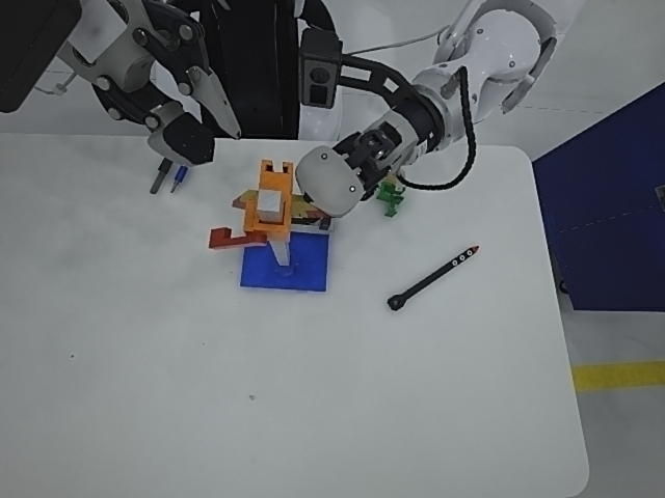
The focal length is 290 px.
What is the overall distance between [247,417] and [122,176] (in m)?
0.41

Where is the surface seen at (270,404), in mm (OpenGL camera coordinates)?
(-90, -226, -416)

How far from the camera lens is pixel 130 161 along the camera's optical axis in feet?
1.50

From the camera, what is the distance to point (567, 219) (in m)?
1.14

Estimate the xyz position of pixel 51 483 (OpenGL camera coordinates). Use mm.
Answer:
(-360, -301, -366)

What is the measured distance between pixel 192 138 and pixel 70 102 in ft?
4.72

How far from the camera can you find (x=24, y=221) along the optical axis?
16.59 inches

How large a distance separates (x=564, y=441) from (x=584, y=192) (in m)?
0.98

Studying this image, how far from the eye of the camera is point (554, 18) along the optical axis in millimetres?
279

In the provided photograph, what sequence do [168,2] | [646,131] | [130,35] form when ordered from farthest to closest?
[168,2], [646,131], [130,35]

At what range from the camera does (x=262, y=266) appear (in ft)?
1.44

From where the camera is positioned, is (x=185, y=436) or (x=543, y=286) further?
(x=543, y=286)

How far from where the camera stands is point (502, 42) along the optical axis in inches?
10.44

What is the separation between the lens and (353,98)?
1360 millimetres

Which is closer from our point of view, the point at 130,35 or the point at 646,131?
the point at 130,35

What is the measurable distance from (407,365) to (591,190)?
108.5 cm

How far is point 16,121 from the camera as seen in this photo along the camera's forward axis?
113.1cm
